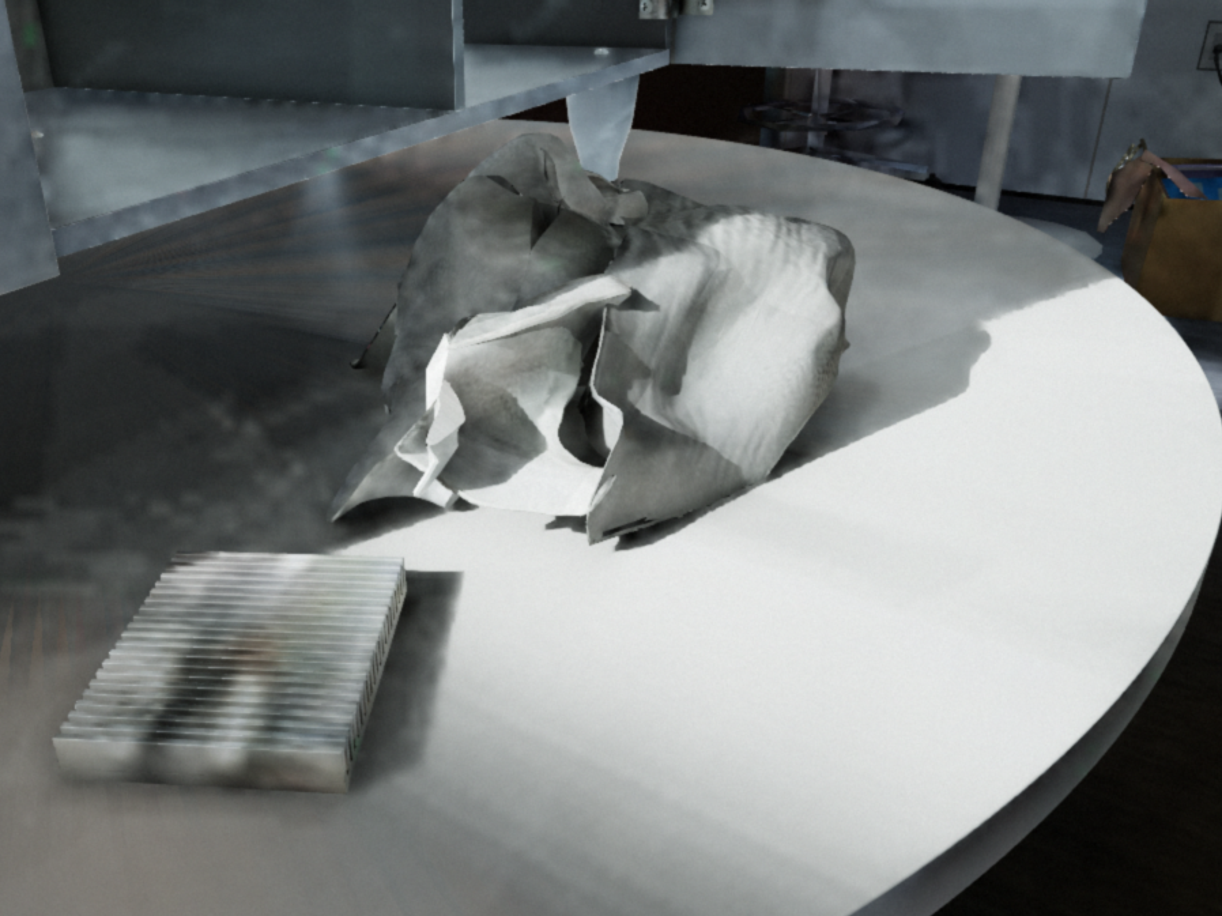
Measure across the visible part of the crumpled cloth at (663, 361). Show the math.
Physical span ~ 14.3 cm
Edge pixels: (385, 319), (832, 388)
Apparent span = sqrt((832 - 385)**2 + (388 - 319)**2) = 452 px
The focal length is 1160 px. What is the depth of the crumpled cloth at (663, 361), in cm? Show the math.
Depth = focal length * physical span / apparent span = 1160 * 14.3 / 452 = 36.7 cm
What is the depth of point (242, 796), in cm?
23.7
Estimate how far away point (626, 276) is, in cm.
34.7
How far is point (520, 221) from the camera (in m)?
0.367
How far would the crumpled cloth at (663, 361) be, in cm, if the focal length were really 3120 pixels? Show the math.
Depth = focal length * physical span / apparent span = 3120 * 14.3 / 452 = 98.7 cm
